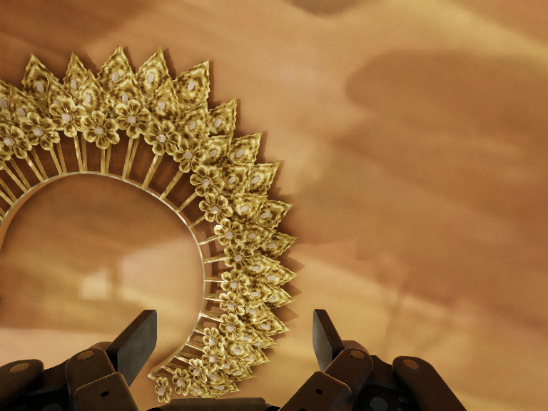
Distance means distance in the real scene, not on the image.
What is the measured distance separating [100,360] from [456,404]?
11.8cm

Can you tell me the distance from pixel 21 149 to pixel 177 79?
120 mm

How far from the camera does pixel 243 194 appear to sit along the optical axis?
19.3 cm

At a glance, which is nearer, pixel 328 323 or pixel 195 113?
pixel 328 323

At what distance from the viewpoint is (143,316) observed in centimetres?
12.9

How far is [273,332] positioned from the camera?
0.215 metres

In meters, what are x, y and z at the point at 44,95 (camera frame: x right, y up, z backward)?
(-0.167, 0.080, -0.186)

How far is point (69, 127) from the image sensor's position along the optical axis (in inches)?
7.02

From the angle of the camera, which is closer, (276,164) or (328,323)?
(328,323)

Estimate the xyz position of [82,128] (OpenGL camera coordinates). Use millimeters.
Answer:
(-135, 54, -180)

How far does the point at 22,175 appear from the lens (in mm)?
194

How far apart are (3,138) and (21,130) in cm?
1.5

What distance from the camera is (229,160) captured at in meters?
0.197

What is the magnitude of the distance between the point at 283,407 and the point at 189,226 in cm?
15.0

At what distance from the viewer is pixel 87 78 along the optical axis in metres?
0.180

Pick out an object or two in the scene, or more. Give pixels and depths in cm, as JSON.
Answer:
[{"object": "ornate gold jewelry", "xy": [253, 275], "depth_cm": 20.5}]

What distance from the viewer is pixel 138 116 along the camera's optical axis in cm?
17.9

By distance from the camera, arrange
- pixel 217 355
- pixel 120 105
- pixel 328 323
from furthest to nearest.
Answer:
pixel 217 355 > pixel 120 105 > pixel 328 323
